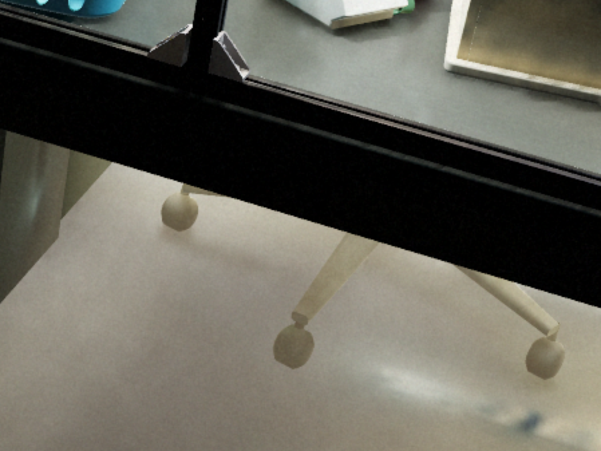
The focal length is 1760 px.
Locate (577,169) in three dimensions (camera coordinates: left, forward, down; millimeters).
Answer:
(-203, 1295, -41)

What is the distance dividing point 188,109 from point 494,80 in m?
0.271

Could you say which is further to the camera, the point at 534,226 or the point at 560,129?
the point at 560,129

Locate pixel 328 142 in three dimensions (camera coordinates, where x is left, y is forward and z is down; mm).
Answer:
(-21, 1314, -62)

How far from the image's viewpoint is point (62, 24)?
1356mm

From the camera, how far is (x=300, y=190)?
4.498ft

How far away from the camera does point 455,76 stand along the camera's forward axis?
144.8cm

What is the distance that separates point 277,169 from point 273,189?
1.8 cm

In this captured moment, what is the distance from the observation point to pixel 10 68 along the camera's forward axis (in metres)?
1.361

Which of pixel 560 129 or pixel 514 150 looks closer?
pixel 514 150

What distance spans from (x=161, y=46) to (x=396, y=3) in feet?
0.872

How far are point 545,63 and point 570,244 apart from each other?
187 mm

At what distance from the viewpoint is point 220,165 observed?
138.1 cm

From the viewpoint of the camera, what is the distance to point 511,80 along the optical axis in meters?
1.446

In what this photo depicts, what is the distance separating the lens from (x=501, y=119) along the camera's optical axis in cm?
139.1

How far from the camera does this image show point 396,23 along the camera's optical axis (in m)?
1.524

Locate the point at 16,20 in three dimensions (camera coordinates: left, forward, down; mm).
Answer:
(219, 1350, -158)

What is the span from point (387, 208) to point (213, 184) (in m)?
0.141

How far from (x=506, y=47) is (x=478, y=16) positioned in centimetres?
3.5

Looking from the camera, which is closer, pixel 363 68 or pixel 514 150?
pixel 514 150

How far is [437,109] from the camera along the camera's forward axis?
138.7 cm
